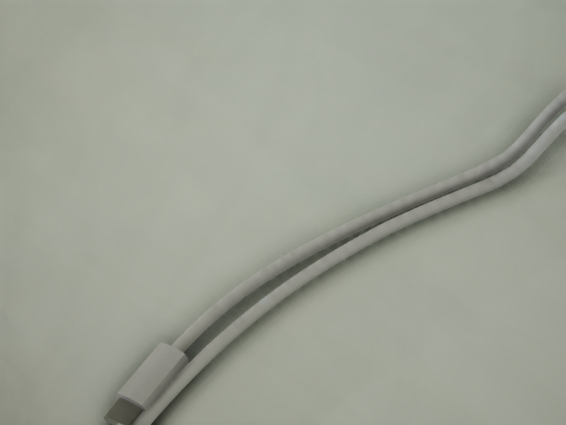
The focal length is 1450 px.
### Distance of the white cable at (x=527, y=159) from the lens, in m? No need to be exact.
Looks like 0.43 m.

### Depth reading at point (x=436, y=233), in m? No need to be exact.
0.43 m.

### camera to point (x=438, y=294) distance pls
Give it in m. No need to be exact.
I'd say 0.41 m.

### Guess how far point (x=181, y=296) is from the lens. Give it in m. No need to be exact.
Depth: 0.42 m.

### So how far is the white cable at (x=527, y=159) from point (x=181, y=296), in m? No need to be exact.
Approximately 0.11 m.

### What's the distance from my viewpoint to point (x=369, y=194), in m? No need to be exact.
Roughly 0.44 m.

### How far back from the lens is point (x=62, y=139), in m? No need to be exact.
Maybe 0.47 m.

### am i right that point (x=217, y=414) is further from camera than point (x=177, y=79)
no

